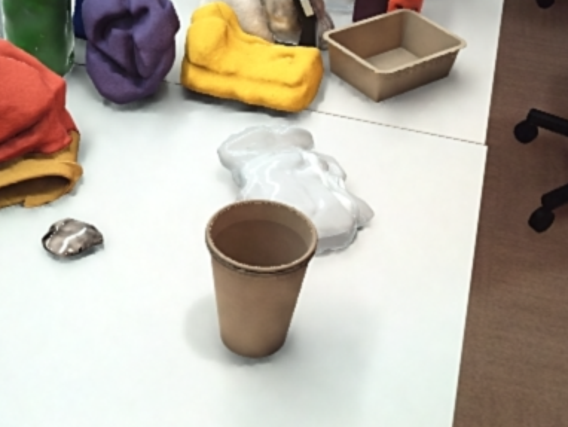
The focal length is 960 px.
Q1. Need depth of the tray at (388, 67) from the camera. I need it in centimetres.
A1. about 111.5 cm

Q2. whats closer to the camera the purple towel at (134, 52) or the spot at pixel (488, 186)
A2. the purple towel at (134, 52)

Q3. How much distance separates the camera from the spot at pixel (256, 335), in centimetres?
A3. about 71.7 cm

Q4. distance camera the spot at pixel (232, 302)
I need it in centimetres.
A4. about 69.8 cm

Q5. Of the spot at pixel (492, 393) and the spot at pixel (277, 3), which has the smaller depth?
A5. the spot at pixel (277, 3)

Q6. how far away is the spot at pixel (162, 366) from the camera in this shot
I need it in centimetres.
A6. about 72.3 cm

